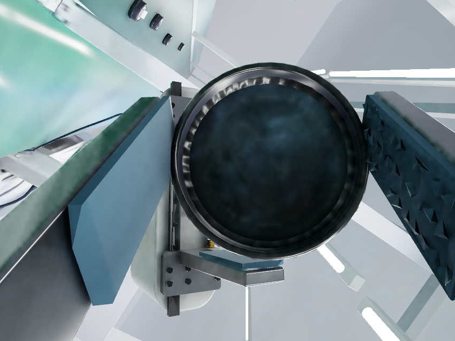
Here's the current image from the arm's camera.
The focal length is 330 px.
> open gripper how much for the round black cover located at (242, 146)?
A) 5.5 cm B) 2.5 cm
A
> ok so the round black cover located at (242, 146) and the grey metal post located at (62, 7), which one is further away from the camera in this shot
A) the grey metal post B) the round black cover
A
